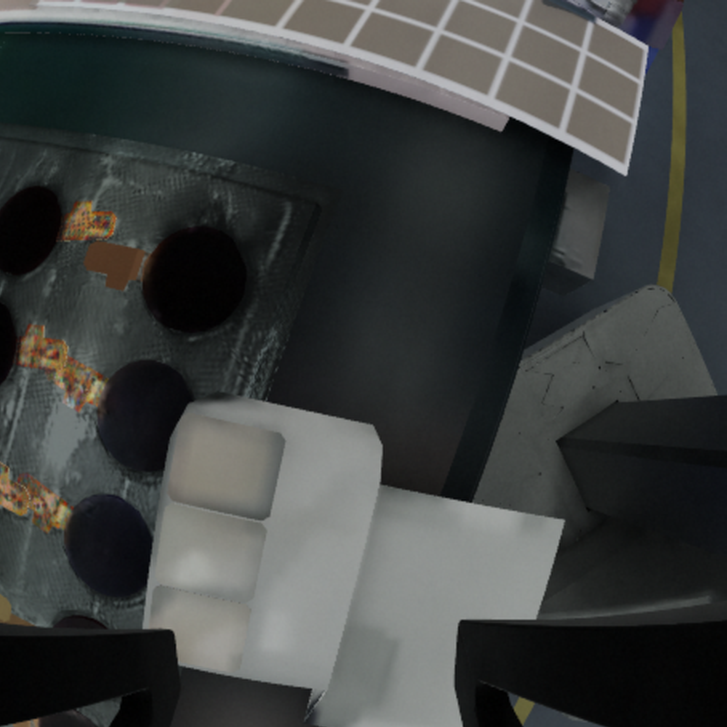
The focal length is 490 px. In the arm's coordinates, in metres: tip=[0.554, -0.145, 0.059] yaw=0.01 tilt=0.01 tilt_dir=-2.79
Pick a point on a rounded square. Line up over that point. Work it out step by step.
Rounded square: at (215, 450)
Spot straight below the gripper: (327, 564)
Error right in the picture ≈ -0.033 m
Error up in the picture ≈ 0.035 m
Picture right, in the arm's axes = (cos(yaw), sin(yaw)) = (cos(0.01), sin(0.01)) = (1.000, 0.010)
Picture up, in the arm's axes = (-sin(yaw), cos(yaw)) = (-0.010, 1.000)
Move = error right * picture right + error up * picture up = -0.033 * (1.000, 0.010) + 0.035 * (-0.010, 1.000) = (-0.033, 0.035) m
Target = tip + move = (0.554, -0.145) + (-0.033, 0.035) = (0.521, -0.110) m
Length of the move = sqrt((-0.033)^2 + 0.035^2) = 0.048 m
Lined up to begin with (within 0.02 m)? 0.048 >= 0.02, so no
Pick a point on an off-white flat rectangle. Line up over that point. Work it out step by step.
Off-white flat rectangle: at (330, 590)
Spot straight below the gripper: (327, 564)
Error right in the picture ≈ 0.001 m
Error up in the picture ≈ -0.009 m
Picture right, in the arm's axes = (cos(yaw), sin(yaw)) = (cos(0.01), sin(0.01)) = (1.000, 0.010)
Picture up, in the arm's axes = (-sin(yaw), cos(yaw)) = (-0.010, 1.000)
Move = error right * picture right + error up * picture up = 0.001 * (1.000, 0.010) + (-0.009) * (-0.010, 1.000) = (0.001, -0.009) m
Target = tip + move = (0.554, -0.145) + (0.001, -0.009) = (0.555, -0.154) m
Length of the move = sqrt(0.001^2 + (-0.009)^2) = 0.009 m
Lined up to begin with (within 0.02 m)? 0.009 < 0.02, so yes
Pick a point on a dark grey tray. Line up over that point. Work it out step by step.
Dark grey tray: at (42, 590)
Spot straight below the gripper: (327, 564)
Error right in the picture ≈ -0.121 m
Error up in the picture ≈ -0.029 m
Picture right, in the arm's axes = (cos(yaw), sin(yaw)) = (cos(0.01), sin(0.01)) = (1.000, 0.010)
Picture up, in the arm's axes = (-sin(yaw), cos(yaw)) = (-0.010, 1.000)
Move = error right * picture right + error up * picture up = -0.121 * (1.000, 0.010) + (-0.029) * (-0.010, 1.000) = (-0.121, -0.030) m
Target = tip + move = (0.554, -0.145) + (-0.121, -0.030) = (0.433, -0.175) m
Length of the move = sqrt((-0.121)^2 + (-0.030)^2) = 0.125 m
Lined up to begin with (within 0.02 m)? 0.125 >= 0.02, so no
